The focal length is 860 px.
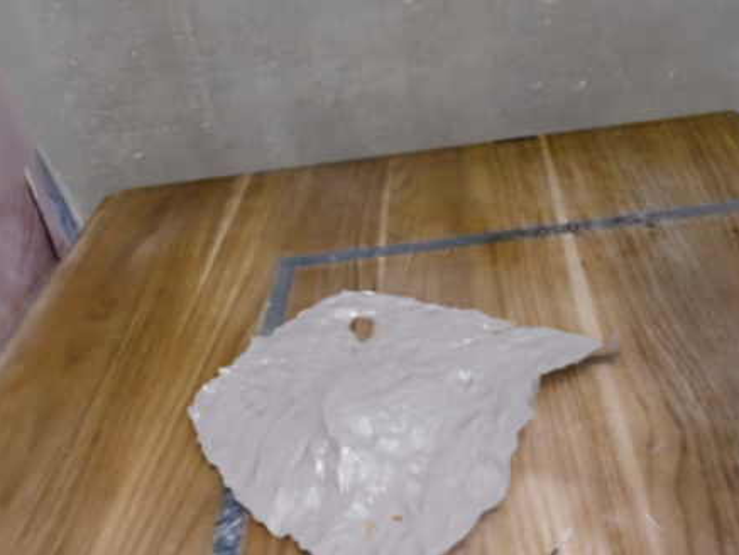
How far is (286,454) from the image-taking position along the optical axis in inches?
22.97

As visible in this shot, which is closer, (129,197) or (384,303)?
(384,303)

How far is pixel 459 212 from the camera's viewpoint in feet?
2.822

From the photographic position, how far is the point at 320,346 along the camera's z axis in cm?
69.9

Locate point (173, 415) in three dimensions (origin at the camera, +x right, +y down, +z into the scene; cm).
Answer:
(-14.9, 10.5, 66.0)

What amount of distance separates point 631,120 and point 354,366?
1.628 ft

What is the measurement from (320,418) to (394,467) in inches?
2.79

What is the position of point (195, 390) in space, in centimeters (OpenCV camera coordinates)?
(-13.7, 8.9, 68.3)

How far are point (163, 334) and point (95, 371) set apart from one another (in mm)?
65

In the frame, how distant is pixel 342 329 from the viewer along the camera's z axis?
2.357ft

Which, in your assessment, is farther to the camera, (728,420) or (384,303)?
(384,303)

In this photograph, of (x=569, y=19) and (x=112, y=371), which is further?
(x=569, y=19)

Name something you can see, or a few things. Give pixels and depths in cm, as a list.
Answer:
- crumpled sheet (447, 403): 60.5 cm

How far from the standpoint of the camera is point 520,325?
681 millimetres

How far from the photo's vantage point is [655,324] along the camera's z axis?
652 millimetres

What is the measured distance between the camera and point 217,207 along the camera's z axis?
96.7 cm

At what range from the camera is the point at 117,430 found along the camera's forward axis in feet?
2.153

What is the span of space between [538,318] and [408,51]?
39.3 cm
